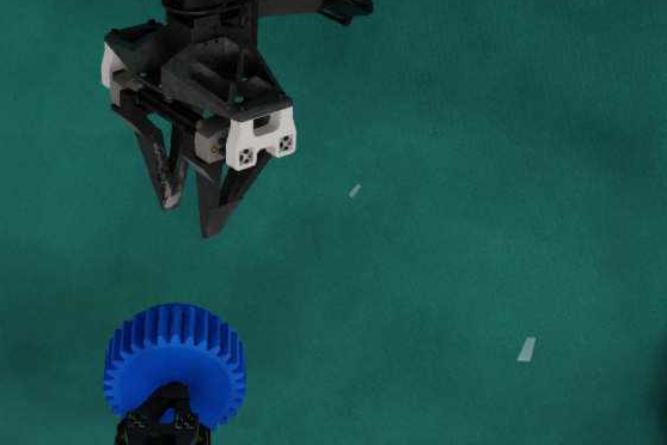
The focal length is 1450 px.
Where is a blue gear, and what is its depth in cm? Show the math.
Pixel: (173, 348)
Endpoints: (105, 356), (246, 373)
Span in the image = sqrt((246 - 105)^2 + (373 - 356)^2) = 142 px
Actual span ≈ 9.7 cm
Depth = focal length * actual span / span in the image = 1450 * 9.7 / 142 = 99.0 cm
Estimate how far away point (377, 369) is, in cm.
113.7
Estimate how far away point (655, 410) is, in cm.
113.9
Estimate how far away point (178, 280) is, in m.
1.14
